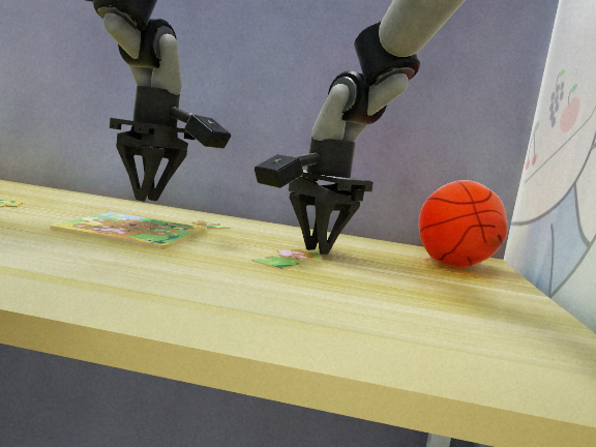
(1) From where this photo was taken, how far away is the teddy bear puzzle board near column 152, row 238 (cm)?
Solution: 65.4 cm
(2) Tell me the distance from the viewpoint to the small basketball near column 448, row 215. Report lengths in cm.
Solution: 71.5 cm
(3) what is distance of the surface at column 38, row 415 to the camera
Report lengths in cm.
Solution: 104.4 cm
